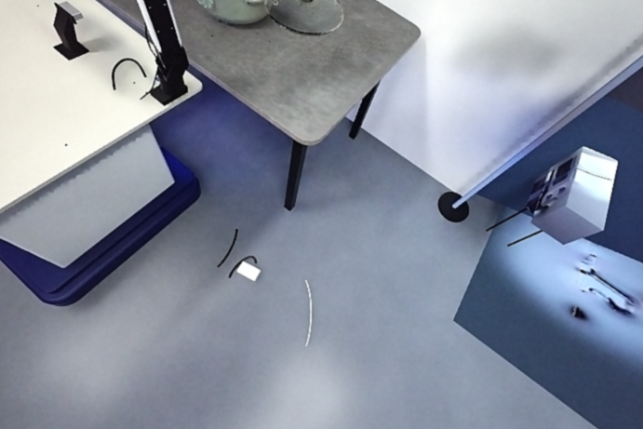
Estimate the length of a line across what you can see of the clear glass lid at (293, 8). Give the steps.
True size ≈ 23.2 cm
Endpoints: (264, 5), (343, 15)
Size in pixels = √((343 − 264)² + (15 − 5)²) = 80 px
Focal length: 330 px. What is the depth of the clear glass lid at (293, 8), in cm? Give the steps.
Distance = focal length × true size / size in pixels = 330 × 23.2 / 80 = 95.7 cm
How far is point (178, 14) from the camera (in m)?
1.098
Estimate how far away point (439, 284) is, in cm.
162.5
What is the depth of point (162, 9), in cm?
71.7
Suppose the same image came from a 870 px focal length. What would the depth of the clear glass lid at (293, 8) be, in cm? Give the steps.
Distance = focal length × true size / size in pixels = 870 × 23.2 / 80 = 252.3 cm
